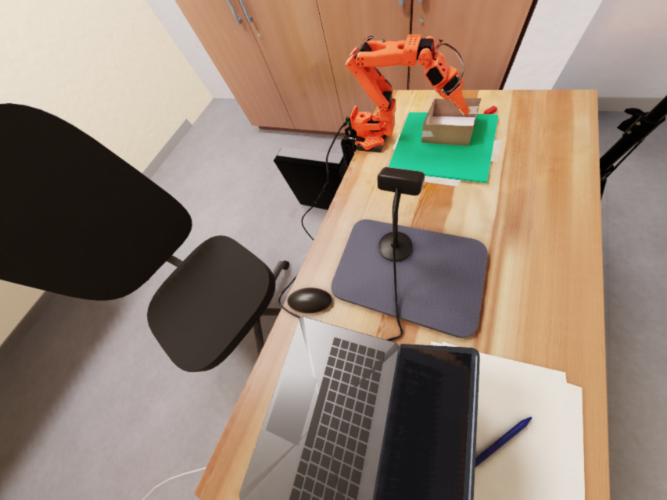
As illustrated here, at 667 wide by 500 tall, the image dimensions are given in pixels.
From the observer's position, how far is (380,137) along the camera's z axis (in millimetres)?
695

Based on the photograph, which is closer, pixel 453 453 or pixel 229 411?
pixel 453 453

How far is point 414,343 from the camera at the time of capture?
0.456 m

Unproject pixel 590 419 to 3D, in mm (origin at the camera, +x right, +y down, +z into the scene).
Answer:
(398, 262, 352)

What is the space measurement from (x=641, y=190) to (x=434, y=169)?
140.0 cm

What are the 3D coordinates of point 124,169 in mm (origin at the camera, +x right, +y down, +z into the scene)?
(-661, -256, 751)

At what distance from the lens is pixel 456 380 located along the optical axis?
0.862ft

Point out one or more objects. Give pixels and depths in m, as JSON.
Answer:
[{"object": "pen", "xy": [511, 433], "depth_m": 0.359}, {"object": "mouse", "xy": [321, 301], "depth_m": 0.514}]

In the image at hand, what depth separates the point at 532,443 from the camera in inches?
13.93

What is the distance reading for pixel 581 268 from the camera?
1.457ft

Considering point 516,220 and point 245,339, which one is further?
point 245,339

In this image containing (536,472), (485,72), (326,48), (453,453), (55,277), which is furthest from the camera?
(326,48)

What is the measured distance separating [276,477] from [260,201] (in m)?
1.611

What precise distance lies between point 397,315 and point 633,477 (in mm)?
1163

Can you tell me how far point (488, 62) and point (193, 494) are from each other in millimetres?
2396

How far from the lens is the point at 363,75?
550 millimetres

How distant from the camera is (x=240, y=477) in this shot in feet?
1.404

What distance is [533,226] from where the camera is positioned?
0.501 m
